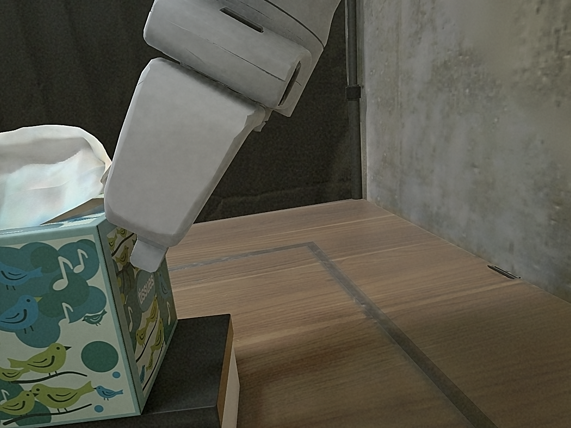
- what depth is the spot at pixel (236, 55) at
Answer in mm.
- approx. 155 mm
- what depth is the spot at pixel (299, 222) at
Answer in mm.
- approx. 854 mm
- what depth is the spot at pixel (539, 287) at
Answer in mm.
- approx. 506 mm
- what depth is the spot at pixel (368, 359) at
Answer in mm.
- approx. 398 mm
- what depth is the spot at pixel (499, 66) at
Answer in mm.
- approx. 520 mm
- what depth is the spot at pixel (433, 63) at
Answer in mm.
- approx. 657 mm
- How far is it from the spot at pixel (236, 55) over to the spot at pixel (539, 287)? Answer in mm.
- approx. 528 mm
